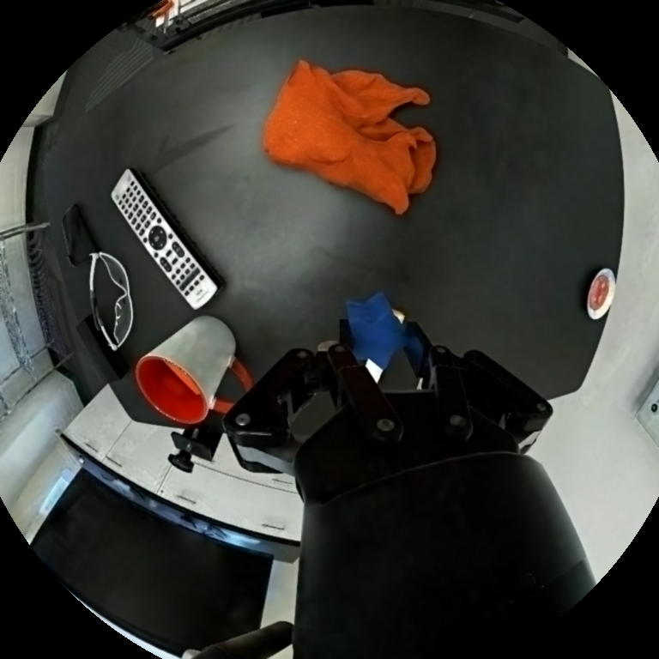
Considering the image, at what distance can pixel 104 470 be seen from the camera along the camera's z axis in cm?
96.7

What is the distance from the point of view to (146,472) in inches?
43.68

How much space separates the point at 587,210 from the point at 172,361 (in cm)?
54.1

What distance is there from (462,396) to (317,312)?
221mm

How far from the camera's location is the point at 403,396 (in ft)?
0.32

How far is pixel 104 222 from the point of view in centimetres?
24.0

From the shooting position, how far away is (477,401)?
119 mm

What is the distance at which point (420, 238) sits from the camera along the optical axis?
24.7 centimetres

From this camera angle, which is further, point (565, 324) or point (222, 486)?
point (222, 486)

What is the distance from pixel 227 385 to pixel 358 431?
0.32 m

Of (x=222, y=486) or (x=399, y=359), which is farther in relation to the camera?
(x=222, y=486)

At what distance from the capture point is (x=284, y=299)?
0.29 metres

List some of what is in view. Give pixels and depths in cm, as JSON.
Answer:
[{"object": "blue star-shaped block", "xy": [377, 334], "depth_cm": 15.9}, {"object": "orange cloth", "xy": [332, 134], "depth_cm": 17.3}, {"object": "flat black pouch", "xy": [82, 244], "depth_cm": 24.0}, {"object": "white remote control", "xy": [166, 233], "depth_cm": 23.2}, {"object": "black table clamp", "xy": [184, 442], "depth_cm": 37.2}, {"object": "clear safety glasses", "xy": [127, 318], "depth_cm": 30.3}]

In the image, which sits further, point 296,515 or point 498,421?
point 296,515

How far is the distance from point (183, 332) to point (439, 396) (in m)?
0.26

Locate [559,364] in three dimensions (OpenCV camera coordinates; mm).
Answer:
(400, 60, 311)

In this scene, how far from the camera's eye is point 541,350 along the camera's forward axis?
0.987ft

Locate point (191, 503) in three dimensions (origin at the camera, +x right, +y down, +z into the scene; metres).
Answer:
(-0.790, 0.997, 1.071)
